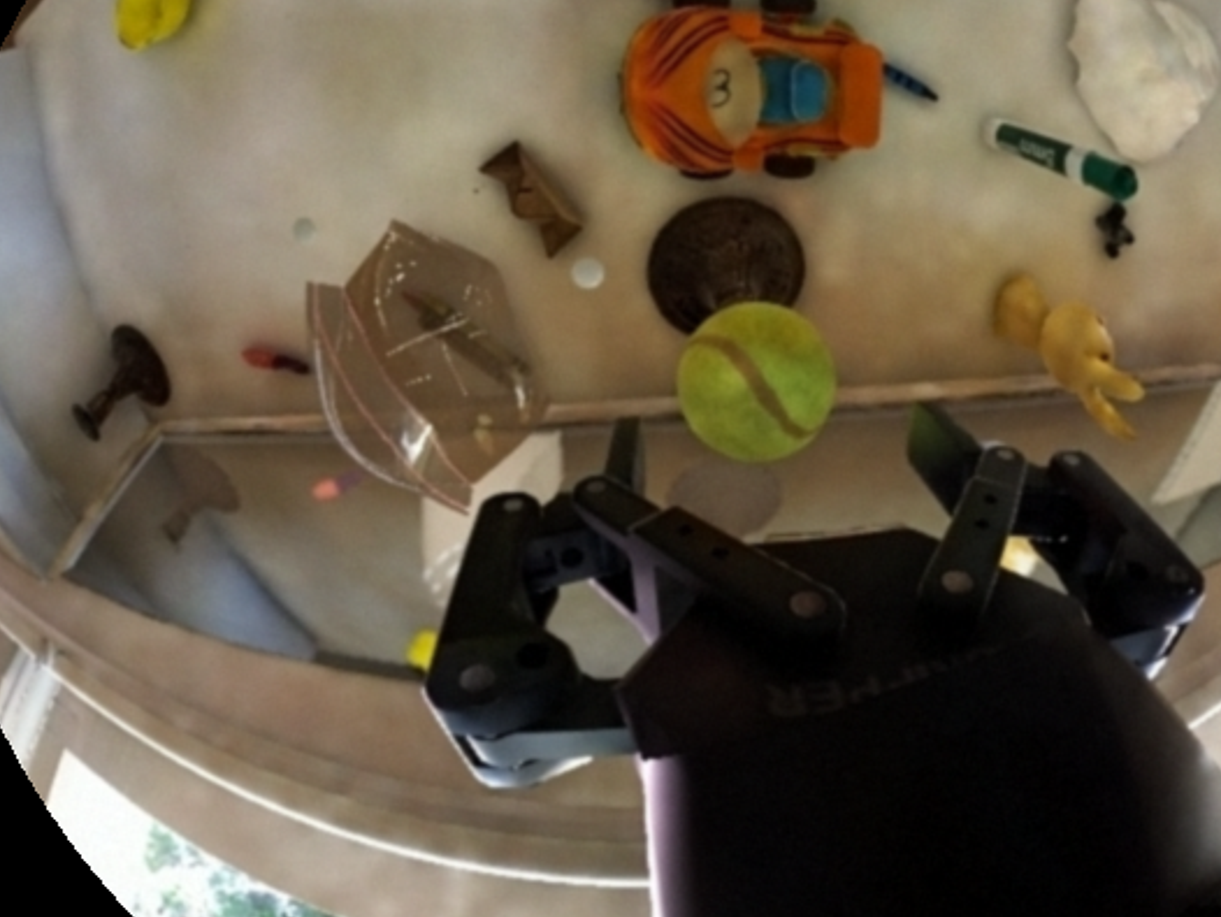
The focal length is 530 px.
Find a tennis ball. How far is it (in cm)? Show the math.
Location: (730, 391)
Opposite edges: (756, 302), (756, 461)
Span in pixels = 461 − 302 = 159 px
Actual span ≈ 6.0 cm
Distance = focal length × actual span ÷ span in pixels = 530 × 6.0 ÷ 159 = 20.0 cm
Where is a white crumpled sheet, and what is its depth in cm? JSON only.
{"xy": [1120, 45], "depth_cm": 18.0}
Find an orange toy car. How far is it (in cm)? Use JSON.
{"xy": [783, 98], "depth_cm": 21.1}
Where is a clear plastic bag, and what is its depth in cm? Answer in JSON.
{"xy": [453, 337], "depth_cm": 25.5}
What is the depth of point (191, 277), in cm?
27.5
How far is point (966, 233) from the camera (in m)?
0.296
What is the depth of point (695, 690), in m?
0.066
